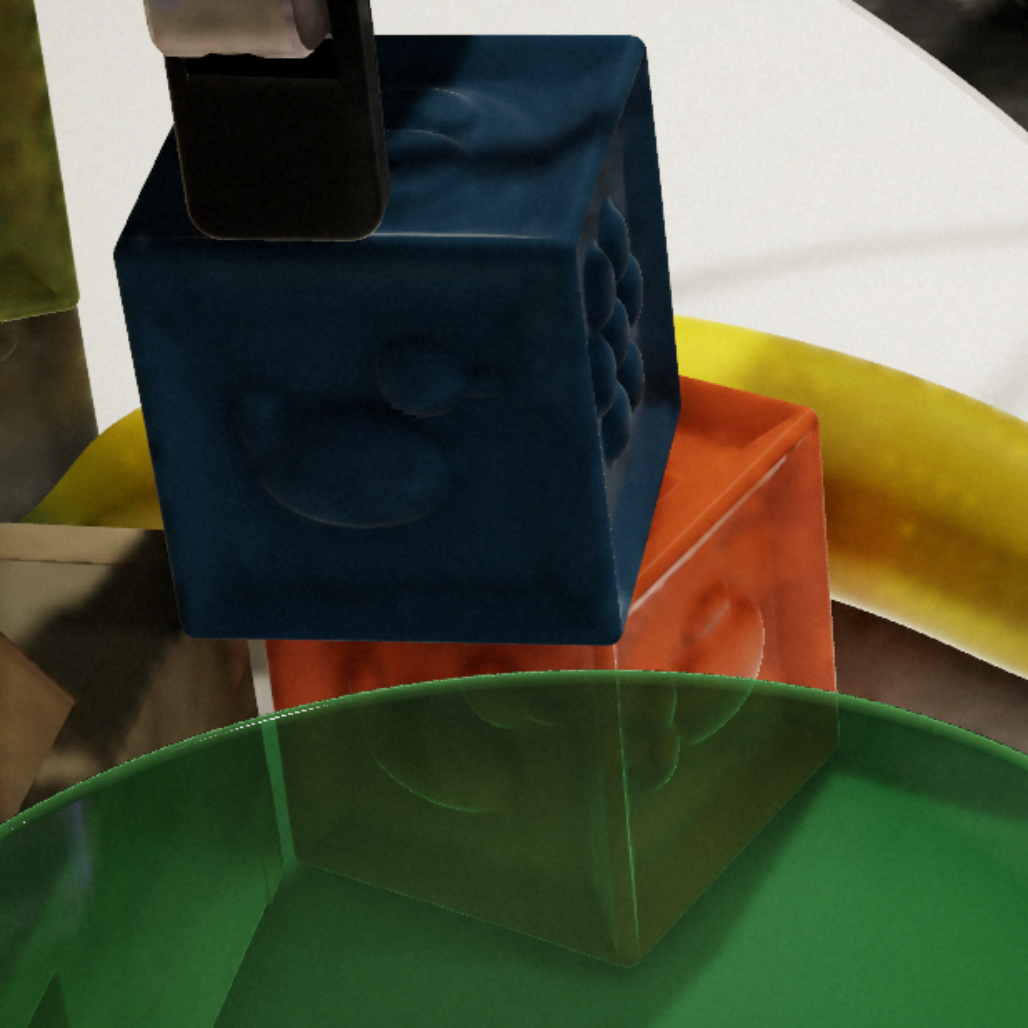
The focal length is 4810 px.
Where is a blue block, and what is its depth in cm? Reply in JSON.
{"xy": [287, 452], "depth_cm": 56.4}
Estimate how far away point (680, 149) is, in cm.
78.7
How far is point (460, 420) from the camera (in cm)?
56.2
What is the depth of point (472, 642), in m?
0.576
